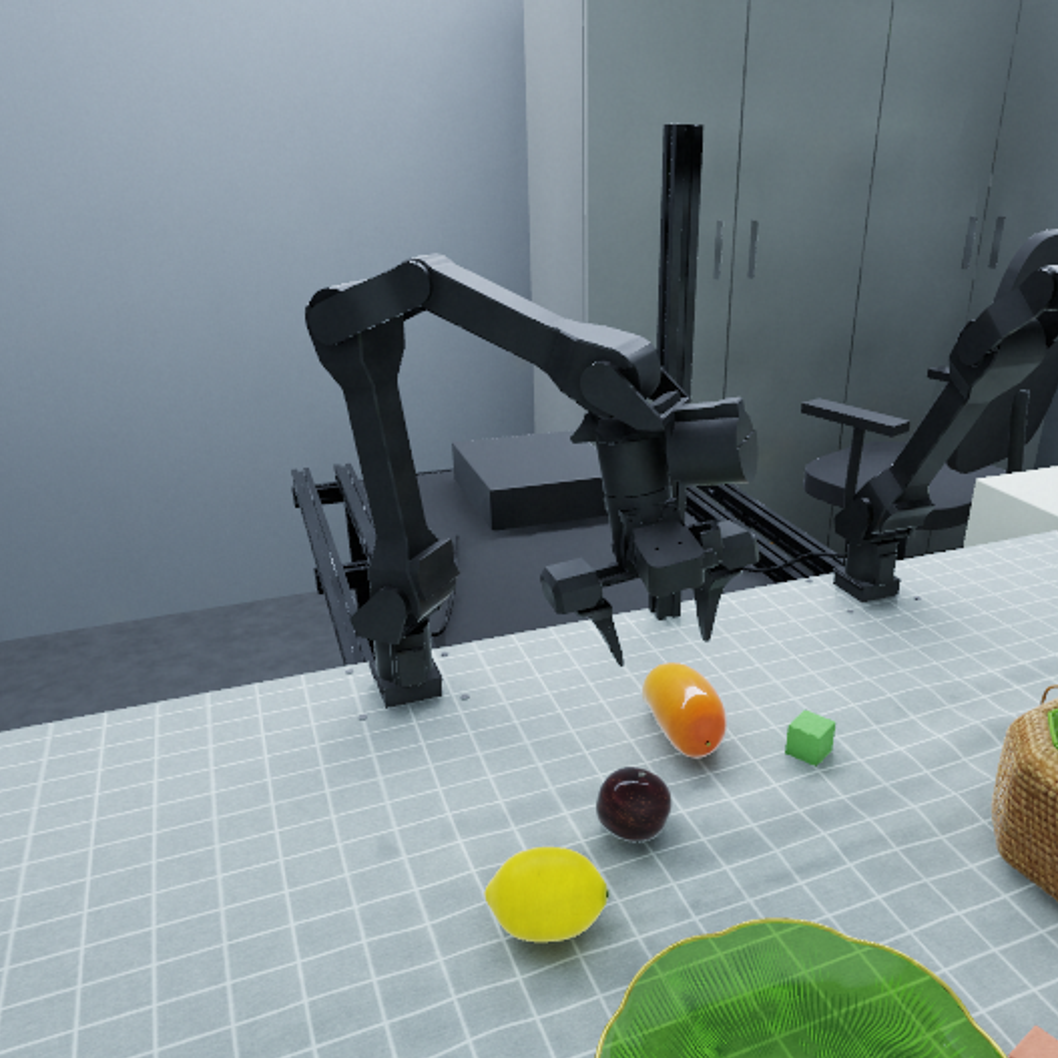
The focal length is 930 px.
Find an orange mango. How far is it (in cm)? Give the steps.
Location: (695, 713)
Opposite edges: (658, 725), (715, 690)
Size in pixels = sqrt((715 - 658)^2 + (725 - 690)^2) = 67 px
Physical size ≈ 6.4 cm
Depth = focal length * physical size / size in pixels = 930 * 6.4 / 67 = 88.8 cm
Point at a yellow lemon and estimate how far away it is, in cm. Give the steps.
Location: (549, 878)
Opposite edges: (509, 933), (585, 857)
Size in pixels = sqrt((585 - 509)^2 + (933 - 857)^2) = 107 px
Physical size ≈ 7.4 cm
Depth = focal length * physical size / size in pixels = 930 * 7.4 / 107 = 64.3 cm
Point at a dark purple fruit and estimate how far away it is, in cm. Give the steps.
Location: (631, 818)
Opposite edges: (596, 804), (672, 804)
Size in pixels = 672 - 596 = 76 px
Physical size ≈ 6.2 cm
Depth = focal length * physical size / size in pixels = 930 * 6.2 / 76 = 75.9 cm
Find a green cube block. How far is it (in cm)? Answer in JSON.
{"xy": [816, 733], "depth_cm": 86.7}
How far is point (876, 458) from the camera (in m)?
2.587
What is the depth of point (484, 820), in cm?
80.2
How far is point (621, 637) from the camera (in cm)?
109.7
